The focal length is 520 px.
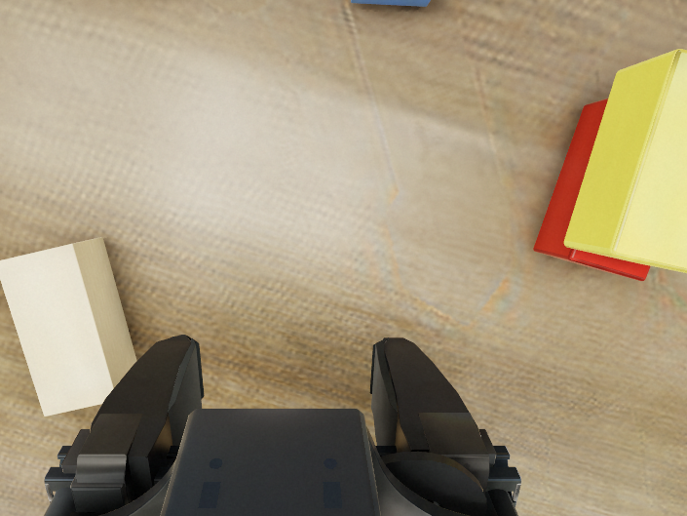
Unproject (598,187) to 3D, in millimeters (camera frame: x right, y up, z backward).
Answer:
(82, 23, -178)

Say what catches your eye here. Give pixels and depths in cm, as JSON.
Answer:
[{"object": "yellow rectangular block", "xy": [683, 154], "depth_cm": 16.1}, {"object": "wooden block", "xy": [50, 303], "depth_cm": 18.1}]

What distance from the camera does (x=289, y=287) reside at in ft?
0.714

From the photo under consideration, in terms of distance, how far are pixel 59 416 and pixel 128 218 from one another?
92 millimetres

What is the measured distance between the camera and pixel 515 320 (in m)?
0.227

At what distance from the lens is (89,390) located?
0.612 feet

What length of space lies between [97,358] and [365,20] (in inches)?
6.45

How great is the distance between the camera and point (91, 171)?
0.673ft

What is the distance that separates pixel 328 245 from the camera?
0.217 metres

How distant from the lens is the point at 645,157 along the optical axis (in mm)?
160

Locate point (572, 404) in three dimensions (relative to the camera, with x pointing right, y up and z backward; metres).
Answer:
(0.098, -0.063, -0.233)

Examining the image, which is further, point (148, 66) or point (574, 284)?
point (574, 284)

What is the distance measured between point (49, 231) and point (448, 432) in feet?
0.585

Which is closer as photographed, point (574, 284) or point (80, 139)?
point (80, 139)

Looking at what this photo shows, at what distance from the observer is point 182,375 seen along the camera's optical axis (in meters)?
0.126

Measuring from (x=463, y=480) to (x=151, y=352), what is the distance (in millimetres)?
84

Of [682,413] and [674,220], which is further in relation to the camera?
[682,413]

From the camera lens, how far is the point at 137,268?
21.2 centimetres
